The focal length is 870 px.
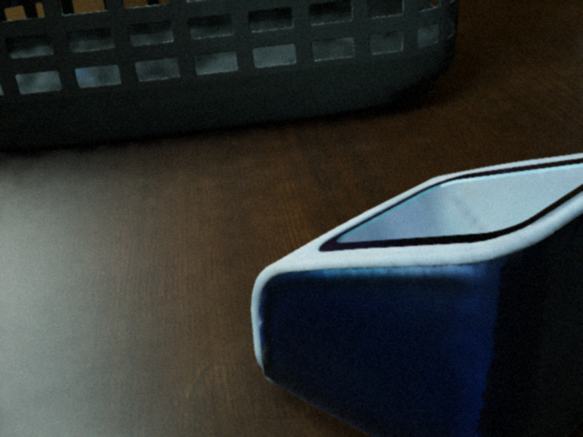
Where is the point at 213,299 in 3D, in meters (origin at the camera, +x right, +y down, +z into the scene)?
(-0.034, 0.036, 0.382)

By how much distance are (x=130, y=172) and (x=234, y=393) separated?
24.2 centimetres

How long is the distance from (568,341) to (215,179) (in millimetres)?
293

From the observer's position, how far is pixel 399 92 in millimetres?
561

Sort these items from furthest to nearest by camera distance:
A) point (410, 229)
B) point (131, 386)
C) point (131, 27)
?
point (131, 27)
point (131, 386)
point (410, 229)

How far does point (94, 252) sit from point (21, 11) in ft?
1.719

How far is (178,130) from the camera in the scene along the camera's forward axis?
0.560 meters

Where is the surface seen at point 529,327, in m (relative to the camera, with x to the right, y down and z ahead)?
(0.062, 0.028, 0.228)

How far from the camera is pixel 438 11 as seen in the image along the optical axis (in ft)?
1.771

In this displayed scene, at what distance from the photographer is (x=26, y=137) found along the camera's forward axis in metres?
0.553

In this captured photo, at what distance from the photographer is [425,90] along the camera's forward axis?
1.893 feet

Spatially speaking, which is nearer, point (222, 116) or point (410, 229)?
point (410, 229)

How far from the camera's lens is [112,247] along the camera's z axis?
43.9 cm

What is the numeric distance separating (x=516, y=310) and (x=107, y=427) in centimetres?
15.8

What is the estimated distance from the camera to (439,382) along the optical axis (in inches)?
9.56

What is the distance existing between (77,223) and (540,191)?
0.888ft

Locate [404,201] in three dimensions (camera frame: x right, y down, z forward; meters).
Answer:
(0.040, -0.006, 0.305)

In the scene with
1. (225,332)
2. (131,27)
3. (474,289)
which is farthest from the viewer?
(131,27)

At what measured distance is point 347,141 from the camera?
543 millimetres

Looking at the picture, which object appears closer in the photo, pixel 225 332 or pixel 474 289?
pixel 474 289

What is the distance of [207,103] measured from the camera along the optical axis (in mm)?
547

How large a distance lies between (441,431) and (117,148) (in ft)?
1.219

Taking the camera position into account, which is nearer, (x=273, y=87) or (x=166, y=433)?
(x=166, y=433)
